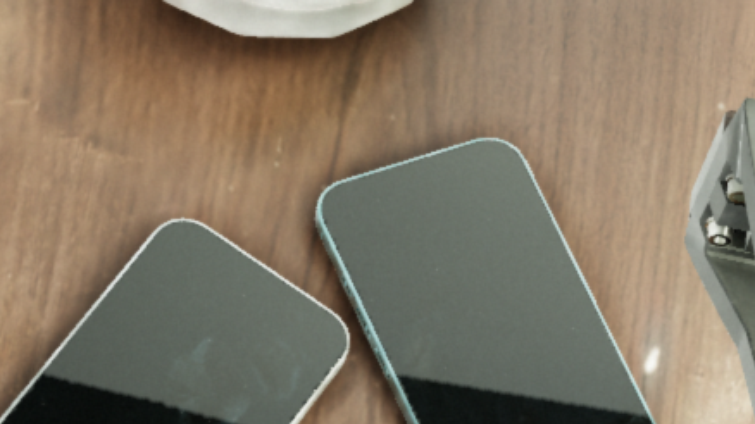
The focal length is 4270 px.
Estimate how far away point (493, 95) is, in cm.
137.6
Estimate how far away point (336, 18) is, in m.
1.357
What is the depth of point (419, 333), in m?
1.315
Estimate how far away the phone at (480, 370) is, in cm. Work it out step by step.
Actual size ≈ 7.2 cm
Edges: (400, 408), (601, 314)
Apparent size = √((601 - 400)² + (408 - 314)²) = 222 px
Distance = focal length × actual size / apparent size = 4270 × 7.2 / 222 = 138.5 cm
